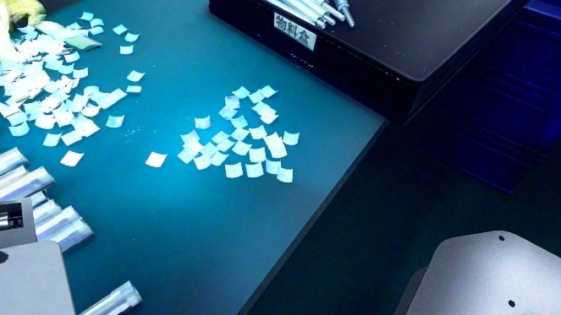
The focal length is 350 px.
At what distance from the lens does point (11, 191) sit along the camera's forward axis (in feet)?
0.92

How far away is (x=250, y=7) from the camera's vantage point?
42.5 cm

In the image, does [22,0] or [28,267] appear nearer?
[28,267]

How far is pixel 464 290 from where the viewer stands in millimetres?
686

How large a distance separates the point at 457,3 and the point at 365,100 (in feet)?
0.88

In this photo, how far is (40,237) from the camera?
27.2cm

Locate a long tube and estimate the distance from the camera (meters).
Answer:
(122,301), 0.241 meters

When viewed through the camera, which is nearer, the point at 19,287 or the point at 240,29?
the point at 19,287

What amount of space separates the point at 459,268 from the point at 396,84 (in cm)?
55.3

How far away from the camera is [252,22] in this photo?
1.437 feet

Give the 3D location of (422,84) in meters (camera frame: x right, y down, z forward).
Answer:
(0.131, -0.067, 0.317)

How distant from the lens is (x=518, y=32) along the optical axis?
37.41 inches

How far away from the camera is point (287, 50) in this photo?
0.42 meters

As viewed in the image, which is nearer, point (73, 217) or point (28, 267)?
point (28, 267)

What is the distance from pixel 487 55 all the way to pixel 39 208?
1164 millimetres

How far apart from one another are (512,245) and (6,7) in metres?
0.97

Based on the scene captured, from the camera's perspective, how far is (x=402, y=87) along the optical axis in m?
0.33

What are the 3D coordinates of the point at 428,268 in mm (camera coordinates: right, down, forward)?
(310, 232, 714)
